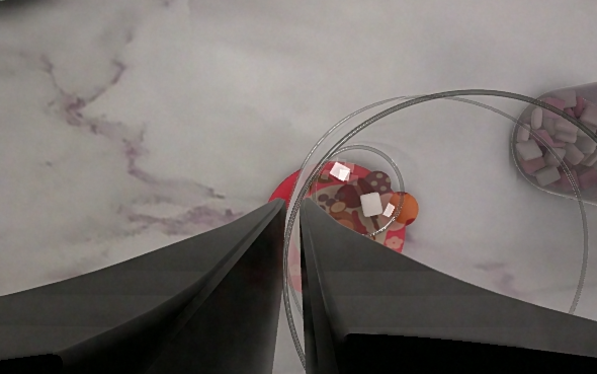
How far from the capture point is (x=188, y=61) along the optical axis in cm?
24.9

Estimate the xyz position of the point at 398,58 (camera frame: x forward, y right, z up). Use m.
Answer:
(0.243, 0.077, 0.102)

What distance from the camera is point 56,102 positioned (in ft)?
0.85

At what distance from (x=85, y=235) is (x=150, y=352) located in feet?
1.00

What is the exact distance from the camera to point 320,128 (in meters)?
0.26

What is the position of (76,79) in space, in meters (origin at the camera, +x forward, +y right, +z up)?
(0.254, -0.173, 0.087)

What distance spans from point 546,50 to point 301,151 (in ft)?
0.67

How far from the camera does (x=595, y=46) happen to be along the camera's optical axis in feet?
0.77

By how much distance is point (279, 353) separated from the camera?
0.950 ft

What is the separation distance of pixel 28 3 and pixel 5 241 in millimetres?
189

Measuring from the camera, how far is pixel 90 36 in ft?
0.81

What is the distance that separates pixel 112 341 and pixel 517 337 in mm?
19

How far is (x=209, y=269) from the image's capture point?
33 mm

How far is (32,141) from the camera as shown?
0.867ft

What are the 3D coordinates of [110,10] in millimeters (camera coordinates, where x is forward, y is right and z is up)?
(244, -144, 138)

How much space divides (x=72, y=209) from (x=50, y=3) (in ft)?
0.53

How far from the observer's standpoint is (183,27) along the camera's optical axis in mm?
244
